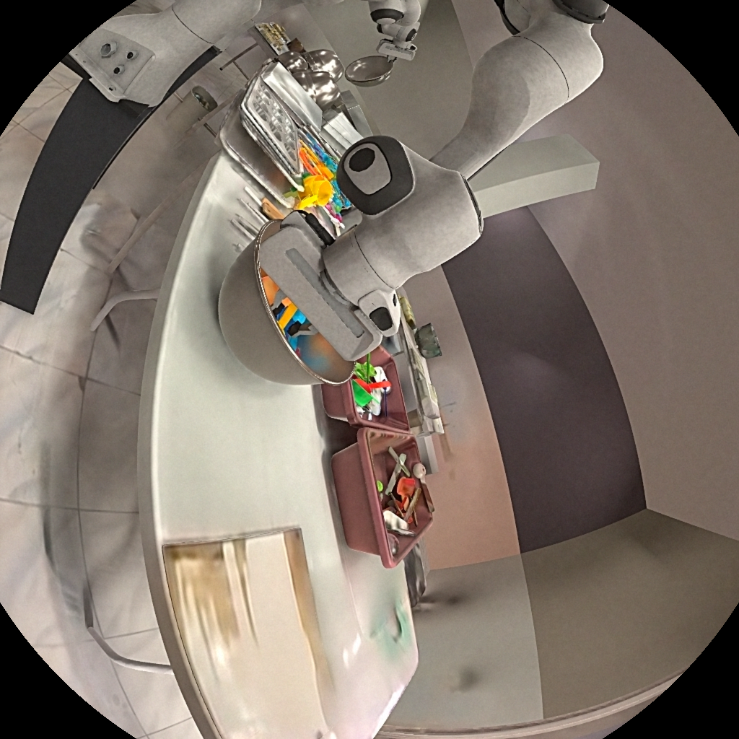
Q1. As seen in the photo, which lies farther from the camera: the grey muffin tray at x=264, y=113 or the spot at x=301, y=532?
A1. grey muffin tray at x=264, y=113

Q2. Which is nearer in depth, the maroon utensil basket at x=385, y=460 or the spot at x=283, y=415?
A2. spot at x=283, y=415

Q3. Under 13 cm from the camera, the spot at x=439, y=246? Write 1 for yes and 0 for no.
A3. 0

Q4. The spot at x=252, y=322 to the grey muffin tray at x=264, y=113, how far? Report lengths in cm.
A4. 59.6

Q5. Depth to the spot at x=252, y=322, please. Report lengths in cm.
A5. 28.3

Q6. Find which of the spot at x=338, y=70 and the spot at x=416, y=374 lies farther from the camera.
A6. spot at x=416, y=374

